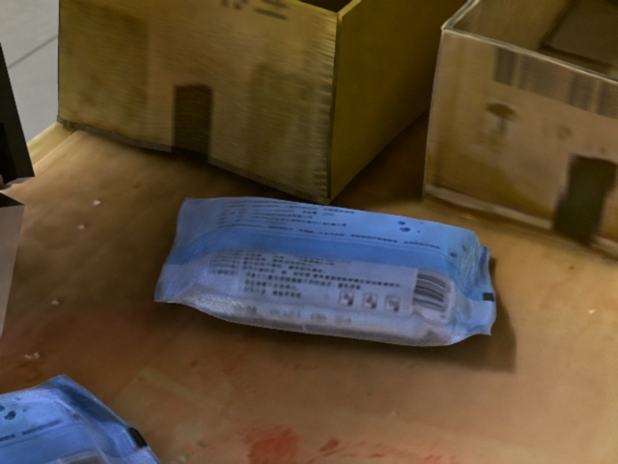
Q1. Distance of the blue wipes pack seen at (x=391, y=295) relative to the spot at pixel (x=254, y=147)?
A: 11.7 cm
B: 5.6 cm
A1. A: 11.7 cm

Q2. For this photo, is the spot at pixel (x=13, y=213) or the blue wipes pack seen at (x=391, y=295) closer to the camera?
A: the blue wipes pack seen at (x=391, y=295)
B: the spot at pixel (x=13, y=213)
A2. B: the spot at pixel (x=13, y=213)

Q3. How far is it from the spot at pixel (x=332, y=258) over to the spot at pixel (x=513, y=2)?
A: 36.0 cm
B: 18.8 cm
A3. B: 18.8 cm

